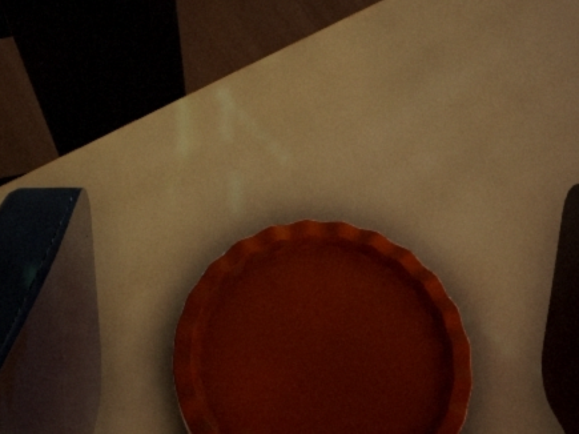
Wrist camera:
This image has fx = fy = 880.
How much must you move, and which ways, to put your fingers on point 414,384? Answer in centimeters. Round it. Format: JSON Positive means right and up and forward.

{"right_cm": 1, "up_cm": -2, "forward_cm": 1}

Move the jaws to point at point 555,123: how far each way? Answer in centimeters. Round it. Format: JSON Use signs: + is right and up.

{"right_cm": 3, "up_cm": 0}

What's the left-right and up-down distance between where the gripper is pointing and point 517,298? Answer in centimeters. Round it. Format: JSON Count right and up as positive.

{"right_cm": 3, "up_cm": -1}

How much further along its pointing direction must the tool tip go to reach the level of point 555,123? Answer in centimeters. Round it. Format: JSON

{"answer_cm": 4}

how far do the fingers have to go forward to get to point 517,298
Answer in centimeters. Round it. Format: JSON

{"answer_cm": 2}

